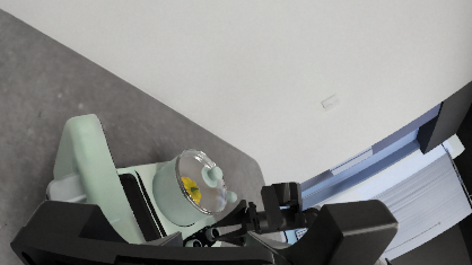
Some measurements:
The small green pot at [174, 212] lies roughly 329 millimeters from the fingertips.
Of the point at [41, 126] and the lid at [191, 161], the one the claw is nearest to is the lid at [191, 161].
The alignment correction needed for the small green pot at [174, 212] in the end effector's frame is 90 millimeters left and 210 millimeters down.
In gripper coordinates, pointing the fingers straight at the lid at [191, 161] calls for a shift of 53 millimeters left and 128 millimeters down.
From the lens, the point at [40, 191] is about 314 millimeters away.
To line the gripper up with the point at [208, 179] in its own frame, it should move 18 millimeters left and 160 millimeters down.
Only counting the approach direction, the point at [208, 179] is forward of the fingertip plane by 283 millimeters.
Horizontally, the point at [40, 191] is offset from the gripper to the left.
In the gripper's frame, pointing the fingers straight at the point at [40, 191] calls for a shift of 320 millimeters left and 87 millimeters down.
